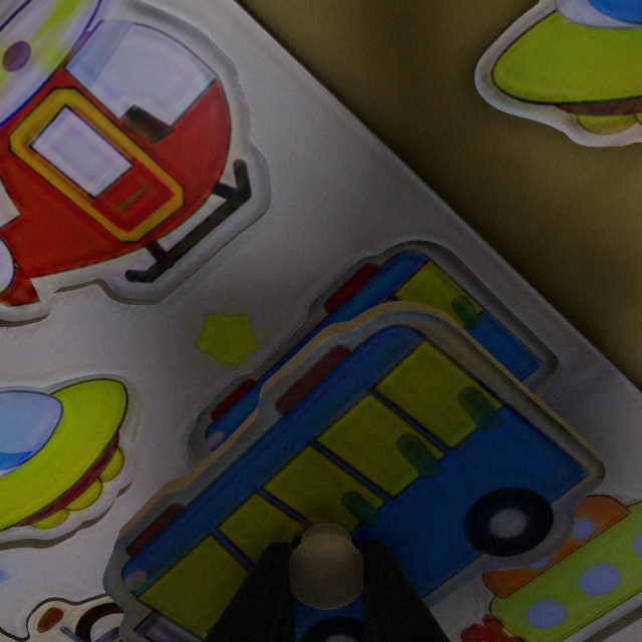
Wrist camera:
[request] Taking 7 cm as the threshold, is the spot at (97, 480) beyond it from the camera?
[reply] yes
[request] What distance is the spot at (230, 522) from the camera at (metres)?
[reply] 0.11 m
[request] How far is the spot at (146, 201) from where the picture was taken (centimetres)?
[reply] 13 cm
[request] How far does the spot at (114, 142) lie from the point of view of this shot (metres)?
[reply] 0.13 m
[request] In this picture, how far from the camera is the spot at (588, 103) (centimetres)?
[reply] 12 cm
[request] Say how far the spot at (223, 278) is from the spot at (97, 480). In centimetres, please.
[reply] 6 cm
